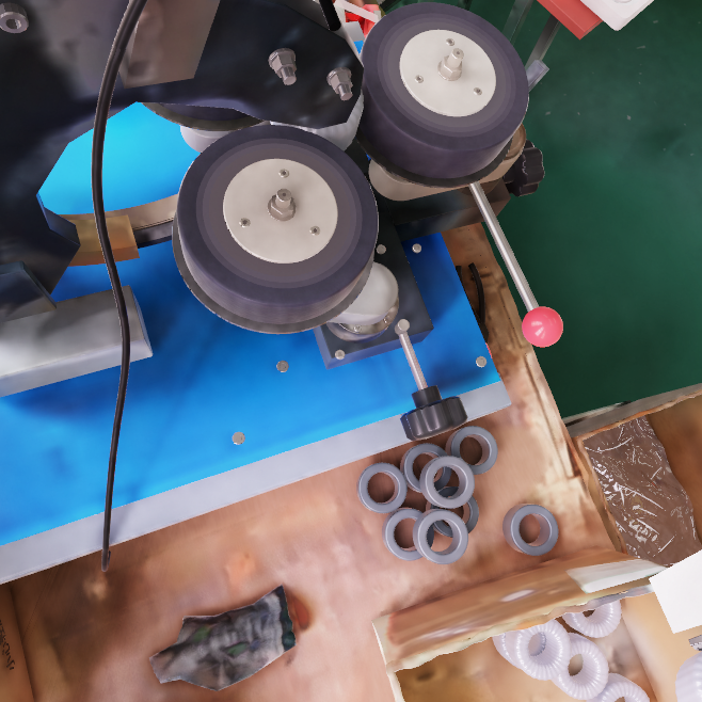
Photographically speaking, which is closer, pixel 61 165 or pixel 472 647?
pixel 61 165

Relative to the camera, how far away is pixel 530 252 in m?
1.67

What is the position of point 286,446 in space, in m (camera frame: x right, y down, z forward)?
(-0.060, 0.089, 0.576)

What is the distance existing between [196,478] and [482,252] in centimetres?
52.2

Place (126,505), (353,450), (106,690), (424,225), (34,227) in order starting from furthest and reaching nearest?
(106,690), (424,225), (353,450), (126,505), (34,227)

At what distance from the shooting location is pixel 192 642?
2.370ft

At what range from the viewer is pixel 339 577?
0.77m

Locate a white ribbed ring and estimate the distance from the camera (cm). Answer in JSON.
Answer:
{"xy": [554, 652], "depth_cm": 68.8}

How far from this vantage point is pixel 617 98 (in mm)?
1794

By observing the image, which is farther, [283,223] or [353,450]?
[353,450]

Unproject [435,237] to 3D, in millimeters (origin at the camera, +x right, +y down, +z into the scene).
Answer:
(93, -124, 665)

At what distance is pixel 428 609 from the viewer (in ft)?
2.37

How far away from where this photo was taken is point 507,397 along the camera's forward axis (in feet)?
2.08

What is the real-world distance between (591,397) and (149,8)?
1.55m

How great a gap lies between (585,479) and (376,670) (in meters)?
0.36

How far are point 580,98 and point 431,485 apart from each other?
1.51 meters

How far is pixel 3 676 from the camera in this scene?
2.200 ft

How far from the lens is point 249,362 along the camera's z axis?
23.23 inches
